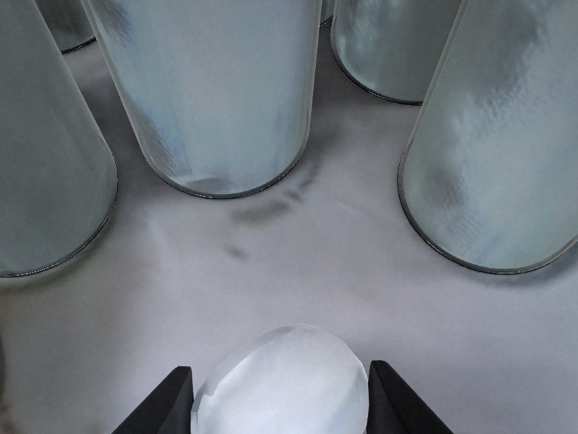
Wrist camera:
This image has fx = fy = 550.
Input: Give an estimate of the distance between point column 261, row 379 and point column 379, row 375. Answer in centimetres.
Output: 2.2 centimetres
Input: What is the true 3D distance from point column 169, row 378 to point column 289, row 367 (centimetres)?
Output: 2.3 centimetres
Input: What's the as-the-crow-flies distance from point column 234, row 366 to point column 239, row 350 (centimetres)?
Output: 0.5 centimetres
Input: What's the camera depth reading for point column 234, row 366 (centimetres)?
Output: 10.6 centimetres
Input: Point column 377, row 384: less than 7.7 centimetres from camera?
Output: No
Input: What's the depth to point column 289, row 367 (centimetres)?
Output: 10.2 centimetres
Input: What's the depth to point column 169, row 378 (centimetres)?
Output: 10.2 centimetres
